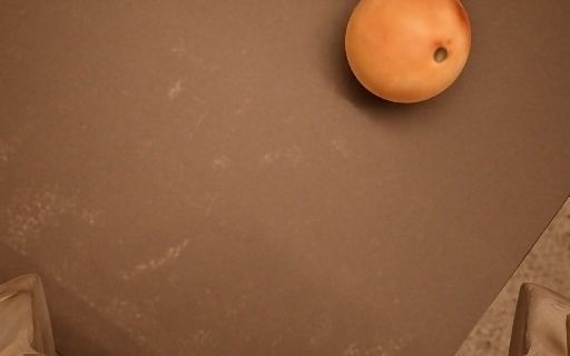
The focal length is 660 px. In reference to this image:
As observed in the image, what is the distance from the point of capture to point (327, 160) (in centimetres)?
31.8

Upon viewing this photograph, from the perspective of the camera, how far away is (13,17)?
11.99 inches

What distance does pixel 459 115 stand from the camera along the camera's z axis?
0.326 m

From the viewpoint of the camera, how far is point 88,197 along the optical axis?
0.306 meters

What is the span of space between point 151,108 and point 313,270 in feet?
0.359

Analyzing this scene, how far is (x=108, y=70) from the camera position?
30.9 centimetres

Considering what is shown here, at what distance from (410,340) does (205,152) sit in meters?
0.135

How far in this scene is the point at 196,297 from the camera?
31.1 cm

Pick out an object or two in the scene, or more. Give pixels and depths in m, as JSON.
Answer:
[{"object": "orange", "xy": [430, 45], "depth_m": 0.270}]

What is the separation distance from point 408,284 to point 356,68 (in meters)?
0.109

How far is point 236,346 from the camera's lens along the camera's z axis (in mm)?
312

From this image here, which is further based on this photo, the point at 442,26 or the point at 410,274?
the point at 410,274

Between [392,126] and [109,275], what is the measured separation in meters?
0.153

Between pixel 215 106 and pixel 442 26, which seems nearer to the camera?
pixel 442 26

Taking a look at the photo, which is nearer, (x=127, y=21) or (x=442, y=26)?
(x=442, y=26)

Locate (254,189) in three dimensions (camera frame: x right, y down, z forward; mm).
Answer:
(-15, 6, 314)

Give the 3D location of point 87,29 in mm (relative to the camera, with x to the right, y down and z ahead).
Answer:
(-93, -70, 308)

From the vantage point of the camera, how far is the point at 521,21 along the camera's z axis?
1.083 feet
